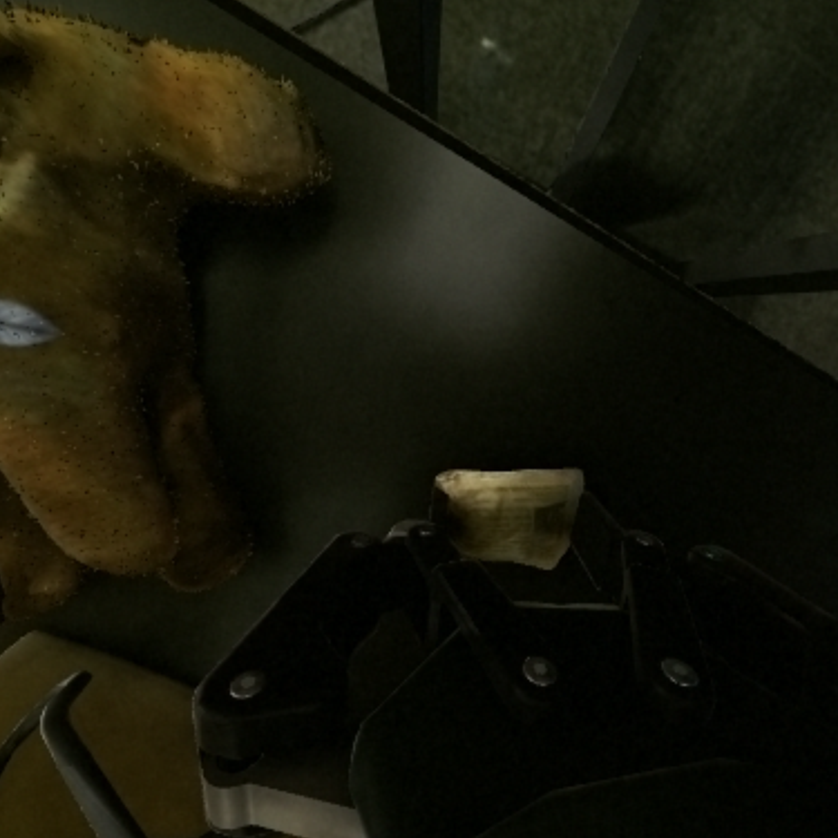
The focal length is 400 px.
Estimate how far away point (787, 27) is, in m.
0.780
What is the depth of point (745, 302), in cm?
90.5
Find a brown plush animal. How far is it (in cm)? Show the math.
Pixel: (97, 202)
Edges: (111, 24), (111, 573)
Span in pixels = 573 − 24 = 549 px
True span ≈ 15.0 cm
Distance from the camera = focal length × true span / span in pixels = 400 × 15.0 / 549 = 10.9 cm
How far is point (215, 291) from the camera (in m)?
0.158
